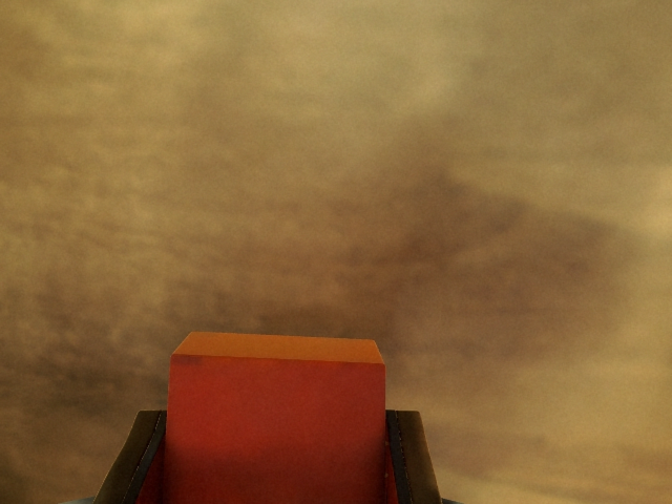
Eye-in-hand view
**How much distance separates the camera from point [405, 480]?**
4.9 in

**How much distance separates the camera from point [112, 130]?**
7.2 in

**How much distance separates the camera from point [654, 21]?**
6.6 in

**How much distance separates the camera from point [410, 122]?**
7.0 in

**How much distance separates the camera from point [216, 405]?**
5.4 in

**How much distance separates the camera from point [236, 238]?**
7.4 in

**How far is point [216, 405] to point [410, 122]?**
3.2 in

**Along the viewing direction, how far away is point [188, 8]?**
6.8 in

